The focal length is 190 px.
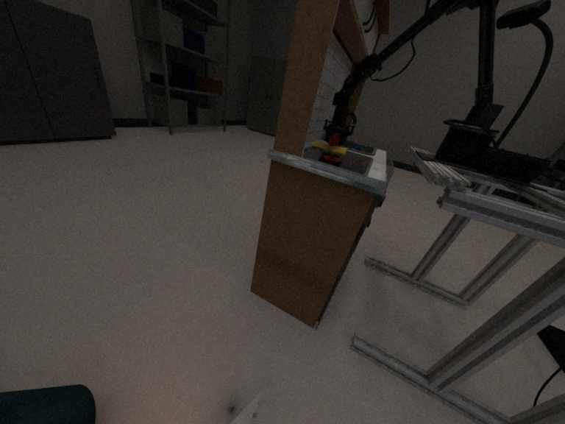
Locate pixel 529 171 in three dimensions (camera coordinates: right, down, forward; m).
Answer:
(0.551, -0.091, 0.435)

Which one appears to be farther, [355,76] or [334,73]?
[334,73]

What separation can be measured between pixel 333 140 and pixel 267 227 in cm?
34.9

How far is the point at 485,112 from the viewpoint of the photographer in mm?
431

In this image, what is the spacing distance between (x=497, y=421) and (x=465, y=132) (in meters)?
0.74

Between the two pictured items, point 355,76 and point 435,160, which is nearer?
point 435,160

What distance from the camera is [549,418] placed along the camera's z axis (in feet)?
1.46

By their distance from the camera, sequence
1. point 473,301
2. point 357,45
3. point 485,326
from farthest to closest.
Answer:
point 473,301
point 357,45
point 485,326

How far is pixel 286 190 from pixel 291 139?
12.4 centimetres

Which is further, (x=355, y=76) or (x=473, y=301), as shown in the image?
(x=473, y=301)

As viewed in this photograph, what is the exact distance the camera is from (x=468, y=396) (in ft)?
1.77

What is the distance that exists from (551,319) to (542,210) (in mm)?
522

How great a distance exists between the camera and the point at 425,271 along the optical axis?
87.7cm

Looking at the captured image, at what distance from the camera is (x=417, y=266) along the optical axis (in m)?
0.91

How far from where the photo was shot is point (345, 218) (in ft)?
1.53

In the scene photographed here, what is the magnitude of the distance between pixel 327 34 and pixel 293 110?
13.8 centimetres

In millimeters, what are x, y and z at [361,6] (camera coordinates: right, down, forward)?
(193, -501, 476)

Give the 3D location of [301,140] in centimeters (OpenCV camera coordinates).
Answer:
(4.5, -16.6, 45.4)

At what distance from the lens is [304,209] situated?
19.85 inches

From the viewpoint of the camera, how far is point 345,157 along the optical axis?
573 mm

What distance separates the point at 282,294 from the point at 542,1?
98.6cm

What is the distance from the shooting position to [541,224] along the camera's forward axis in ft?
1.08

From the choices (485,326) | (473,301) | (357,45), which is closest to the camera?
(485,326)
